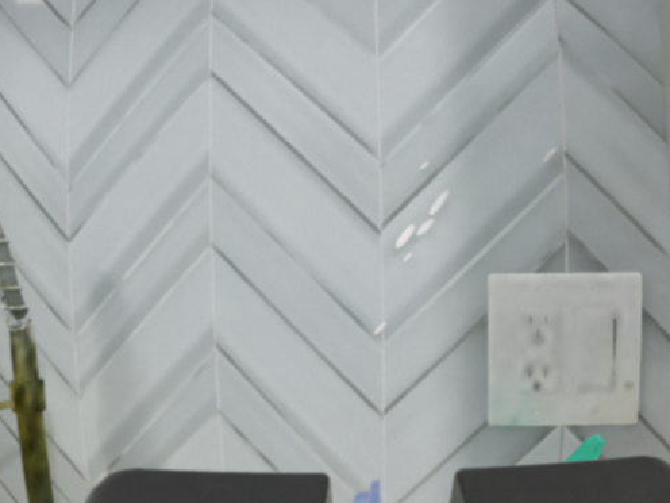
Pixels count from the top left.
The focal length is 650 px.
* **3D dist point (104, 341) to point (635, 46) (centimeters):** 53.1
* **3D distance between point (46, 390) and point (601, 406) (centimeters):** 51.6
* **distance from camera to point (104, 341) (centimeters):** 58.2
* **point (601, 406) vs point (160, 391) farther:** point (160, 391)
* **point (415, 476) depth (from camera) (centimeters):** 51.8
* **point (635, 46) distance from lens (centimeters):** 46.7
